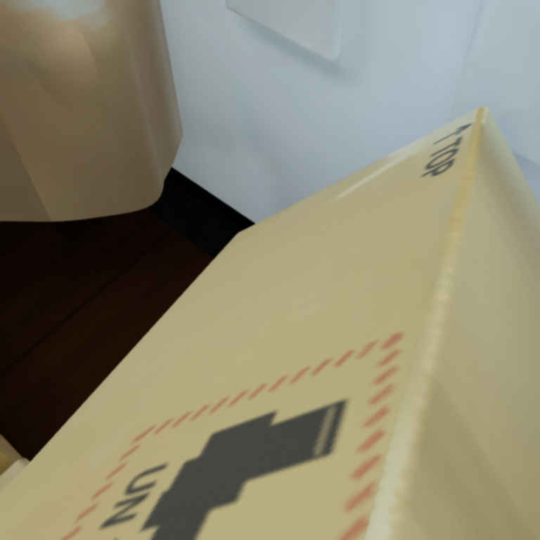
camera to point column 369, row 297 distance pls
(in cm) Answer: 17.4 centimeters
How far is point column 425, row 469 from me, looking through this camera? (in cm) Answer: 10.9 centimeters
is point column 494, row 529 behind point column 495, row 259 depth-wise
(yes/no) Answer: No
